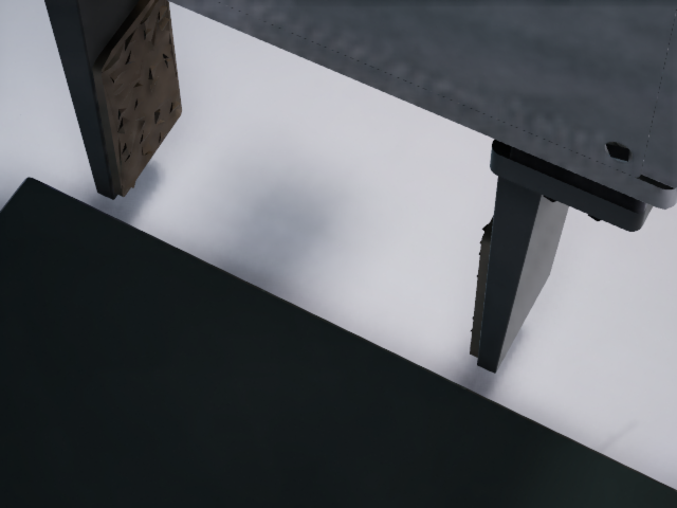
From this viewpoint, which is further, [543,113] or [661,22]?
[543,113]

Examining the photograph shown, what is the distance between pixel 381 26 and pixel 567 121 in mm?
32

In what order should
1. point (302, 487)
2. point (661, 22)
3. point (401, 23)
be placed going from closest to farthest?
1. point (661, 22)
2. point (401, 23)
3. point (302, 487)

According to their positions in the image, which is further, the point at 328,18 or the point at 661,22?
the point at 328,18

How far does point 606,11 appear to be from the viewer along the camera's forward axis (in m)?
0.28

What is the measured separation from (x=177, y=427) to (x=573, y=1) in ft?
0.47

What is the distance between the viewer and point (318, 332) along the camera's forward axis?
40.4 cm

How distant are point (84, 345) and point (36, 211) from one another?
0.03m

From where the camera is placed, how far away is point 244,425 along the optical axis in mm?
393

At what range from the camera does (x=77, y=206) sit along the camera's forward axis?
419mm

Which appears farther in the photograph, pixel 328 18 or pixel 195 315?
pixel 195 315

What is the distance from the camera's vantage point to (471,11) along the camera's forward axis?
300mm

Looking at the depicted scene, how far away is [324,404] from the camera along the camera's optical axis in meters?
0.40

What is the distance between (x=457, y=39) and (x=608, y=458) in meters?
0.11

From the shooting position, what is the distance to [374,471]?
1.273 ft

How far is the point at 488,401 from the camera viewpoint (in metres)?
0.40

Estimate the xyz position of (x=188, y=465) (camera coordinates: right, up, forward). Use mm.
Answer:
(-28, -40, 389)

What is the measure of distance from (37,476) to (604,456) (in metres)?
0.11

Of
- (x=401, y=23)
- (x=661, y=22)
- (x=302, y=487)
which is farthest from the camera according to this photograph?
(x=302, y=487)

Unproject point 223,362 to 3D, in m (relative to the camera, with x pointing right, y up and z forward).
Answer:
(-0.022, -0.021, 0.400)

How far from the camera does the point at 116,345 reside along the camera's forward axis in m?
0.40

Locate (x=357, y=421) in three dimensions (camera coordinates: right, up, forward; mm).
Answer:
(4, -32, 394)

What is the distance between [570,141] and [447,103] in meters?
0.02
